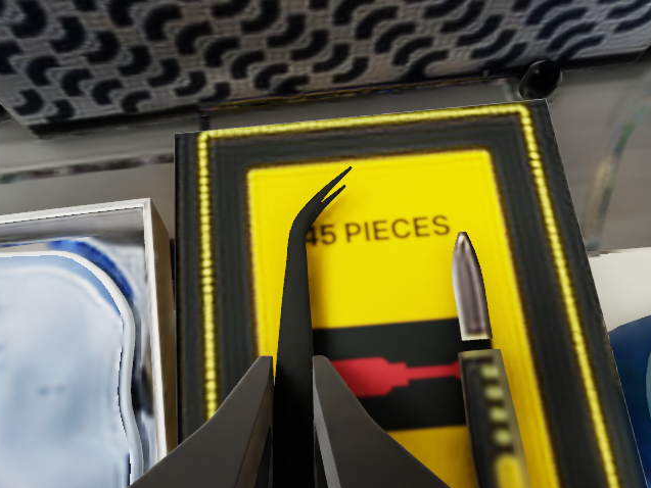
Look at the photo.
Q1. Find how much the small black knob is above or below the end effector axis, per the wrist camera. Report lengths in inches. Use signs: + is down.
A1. -2.1

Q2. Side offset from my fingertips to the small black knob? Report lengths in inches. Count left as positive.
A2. -3.5

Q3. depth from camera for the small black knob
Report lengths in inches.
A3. 6.9

